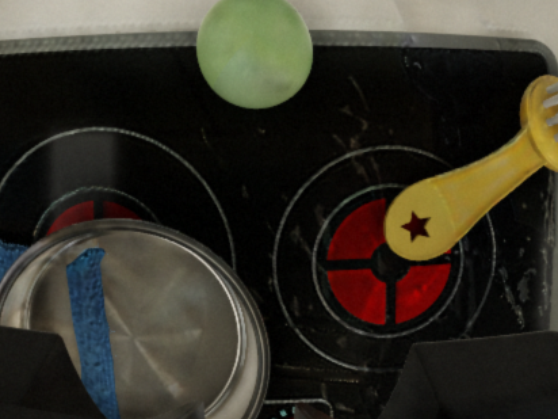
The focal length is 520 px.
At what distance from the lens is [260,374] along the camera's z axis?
0.563ft

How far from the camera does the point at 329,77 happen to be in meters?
0.193

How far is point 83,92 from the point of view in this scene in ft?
0.624

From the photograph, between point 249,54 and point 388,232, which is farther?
point 388,232

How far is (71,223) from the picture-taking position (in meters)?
0.193

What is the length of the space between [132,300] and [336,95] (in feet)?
0.365

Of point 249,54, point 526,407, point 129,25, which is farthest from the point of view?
point 129,25

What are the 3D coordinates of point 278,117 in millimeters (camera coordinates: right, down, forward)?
(0, -35, 194)

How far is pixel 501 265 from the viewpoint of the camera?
20.1cm

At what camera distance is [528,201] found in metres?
0.200

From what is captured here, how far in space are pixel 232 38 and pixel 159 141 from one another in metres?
0.058

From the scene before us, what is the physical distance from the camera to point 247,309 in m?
0.170

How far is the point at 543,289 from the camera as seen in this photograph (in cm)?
20.3

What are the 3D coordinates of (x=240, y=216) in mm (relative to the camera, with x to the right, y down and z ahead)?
(-15, 3, 196)

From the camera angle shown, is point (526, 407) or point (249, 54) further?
point (249, 54)

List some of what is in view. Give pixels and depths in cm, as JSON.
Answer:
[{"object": "green ball", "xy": [259, 49], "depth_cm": 15.2}, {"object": "yellow dish brush", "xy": [471, 187], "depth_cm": 18.9}]

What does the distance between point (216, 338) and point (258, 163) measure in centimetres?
7.0
